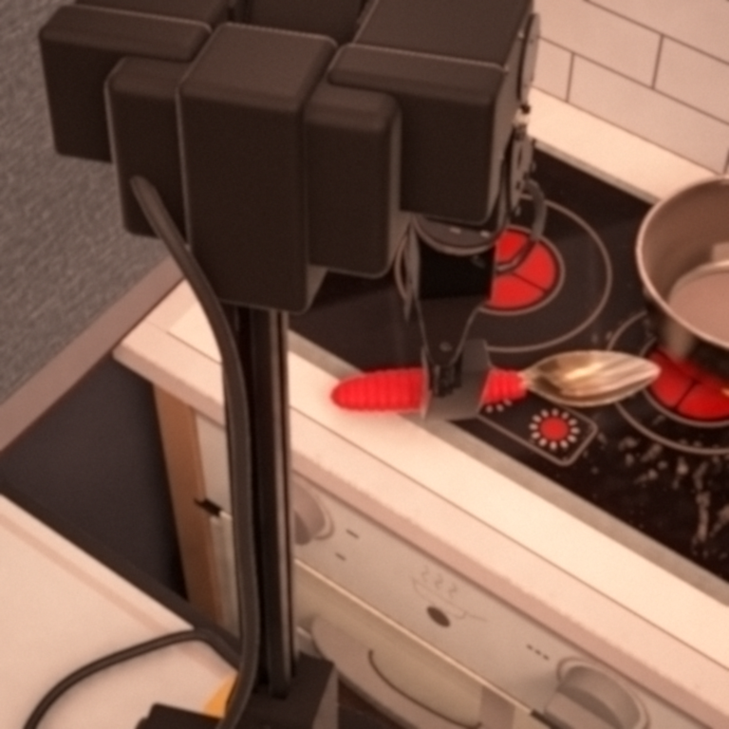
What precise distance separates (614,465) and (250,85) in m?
0.447

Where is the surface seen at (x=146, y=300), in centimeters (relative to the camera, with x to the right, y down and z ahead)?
(-11.1, -3.3, 82.5)

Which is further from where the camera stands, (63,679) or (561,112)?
(561,112)

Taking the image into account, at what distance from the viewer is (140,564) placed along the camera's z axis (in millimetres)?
979

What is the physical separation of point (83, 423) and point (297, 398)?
0.127m

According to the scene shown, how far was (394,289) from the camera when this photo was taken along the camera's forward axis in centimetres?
82.9

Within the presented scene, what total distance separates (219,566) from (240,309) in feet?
1.823

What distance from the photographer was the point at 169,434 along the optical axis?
0.850 metres

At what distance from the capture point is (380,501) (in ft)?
2.475

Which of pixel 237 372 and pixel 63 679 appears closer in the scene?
pixel 237 372

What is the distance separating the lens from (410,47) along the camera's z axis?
36.4 cm

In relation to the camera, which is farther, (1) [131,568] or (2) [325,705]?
(1) [131,568]

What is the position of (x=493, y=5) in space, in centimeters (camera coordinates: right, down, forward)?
(3.0, -8.4, 37.9)

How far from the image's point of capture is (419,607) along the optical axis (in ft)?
2.653

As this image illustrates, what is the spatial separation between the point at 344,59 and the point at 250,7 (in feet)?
0.140

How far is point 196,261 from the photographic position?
378 mm

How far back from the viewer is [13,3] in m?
0.648

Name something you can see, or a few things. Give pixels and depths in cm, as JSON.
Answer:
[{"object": "spoon", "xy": [608, 381], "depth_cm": 78.4}, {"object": "cable", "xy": [36, 719], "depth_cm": 67.6}]
